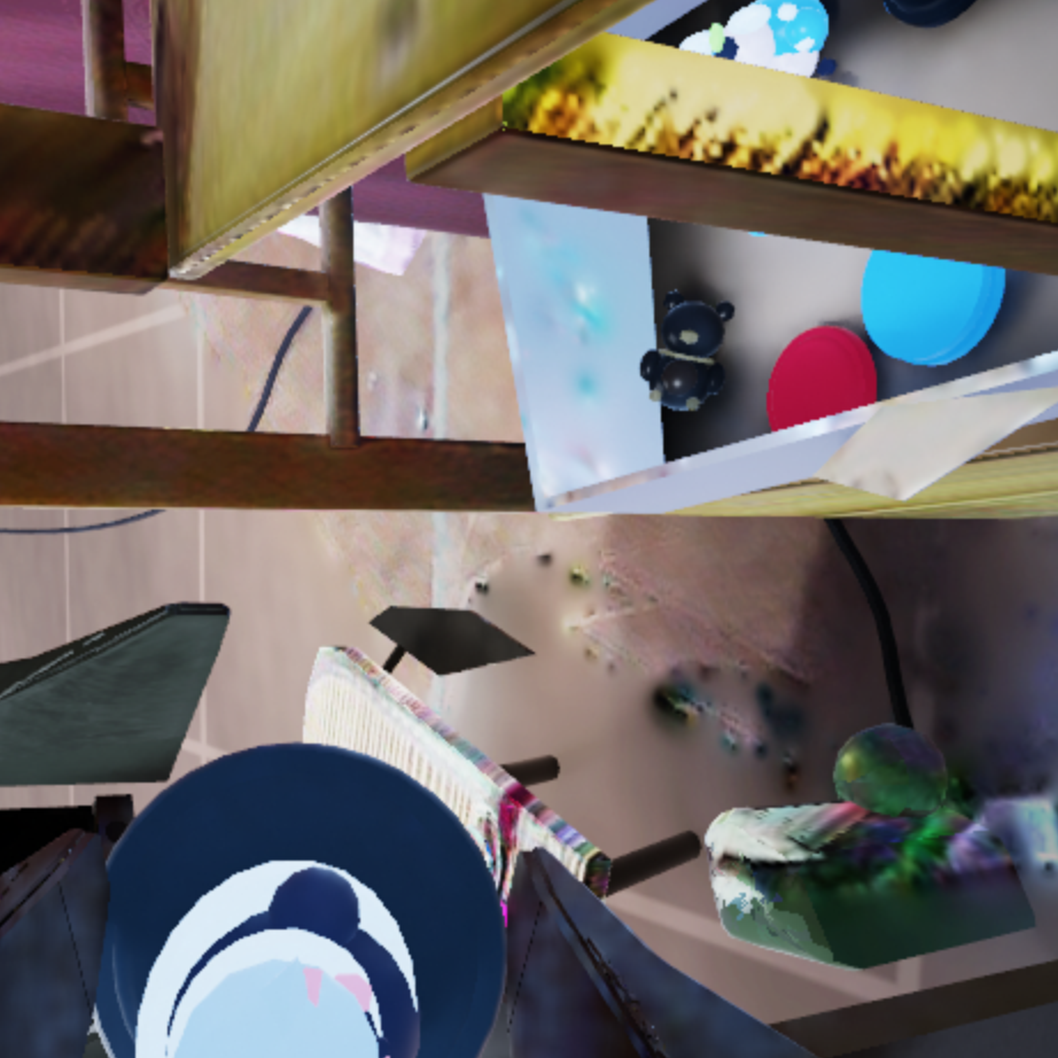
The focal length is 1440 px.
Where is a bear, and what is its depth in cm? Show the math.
Position in the image: (668, 372)
Edge pixels: (674, 408), (697, 303)
Size in pixels = √((697 − 674)² + (408 − 303)²) = 107 px
Real size ≈ 3.8 cm
Distance from the camera = focal length × real size / size in pixels = 1440 × 3.8 / 107 = 51.1 cm
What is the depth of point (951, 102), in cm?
44.2
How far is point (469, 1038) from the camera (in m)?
0.154
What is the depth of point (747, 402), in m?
0.525
